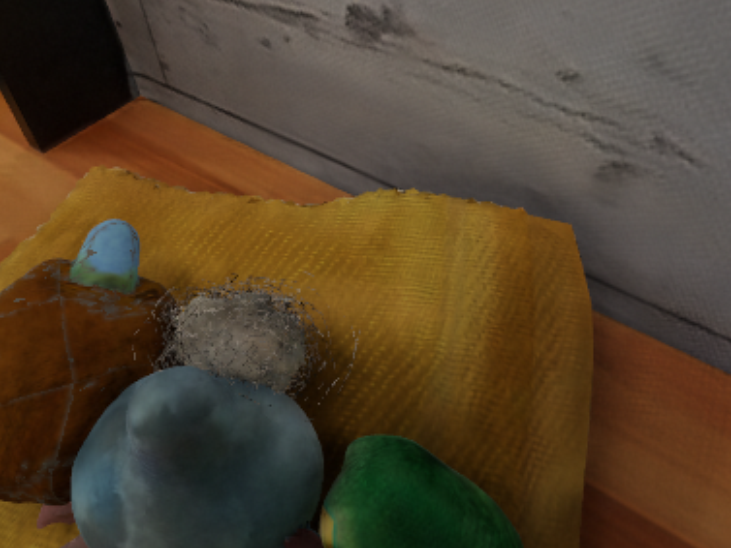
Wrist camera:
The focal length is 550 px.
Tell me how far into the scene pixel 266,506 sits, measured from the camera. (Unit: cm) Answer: 10 cm
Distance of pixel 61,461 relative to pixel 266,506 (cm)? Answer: 4 cm
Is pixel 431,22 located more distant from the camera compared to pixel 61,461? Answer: yes
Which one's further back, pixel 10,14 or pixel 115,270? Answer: pixel 10,14
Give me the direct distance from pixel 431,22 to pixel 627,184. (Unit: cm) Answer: 7 cm
